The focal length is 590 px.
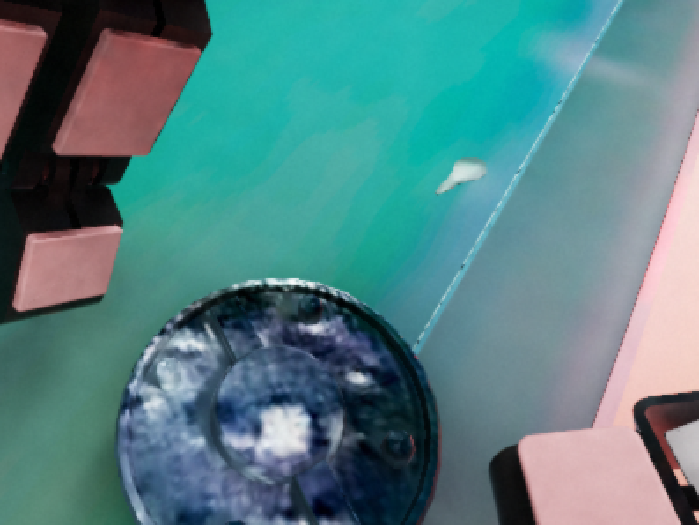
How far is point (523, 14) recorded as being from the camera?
285 mm

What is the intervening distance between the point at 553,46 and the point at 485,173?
0.097 meters

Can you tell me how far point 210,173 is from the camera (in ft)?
0.668

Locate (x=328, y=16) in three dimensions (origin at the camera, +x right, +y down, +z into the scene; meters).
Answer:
(-0.011, -0.121, 0.275)

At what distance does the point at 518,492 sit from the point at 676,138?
0.172m

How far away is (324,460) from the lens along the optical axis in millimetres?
126

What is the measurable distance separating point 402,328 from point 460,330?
0.63 inches

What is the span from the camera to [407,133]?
0.225 m

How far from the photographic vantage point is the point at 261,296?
15.2 cm

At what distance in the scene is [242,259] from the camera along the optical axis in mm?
182

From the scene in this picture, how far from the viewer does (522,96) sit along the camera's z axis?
24.4 cm

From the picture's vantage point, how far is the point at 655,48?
273mm

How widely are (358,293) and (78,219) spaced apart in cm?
8.3

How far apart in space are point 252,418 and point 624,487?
0.067 meters

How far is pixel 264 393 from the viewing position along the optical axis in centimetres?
13.1

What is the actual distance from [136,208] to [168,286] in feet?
0.115

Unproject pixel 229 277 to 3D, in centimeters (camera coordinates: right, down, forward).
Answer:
(-3.7, 0.4, 17.8)

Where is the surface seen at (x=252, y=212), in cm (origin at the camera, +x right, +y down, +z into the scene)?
(-3.3, -1.8, 19.4)
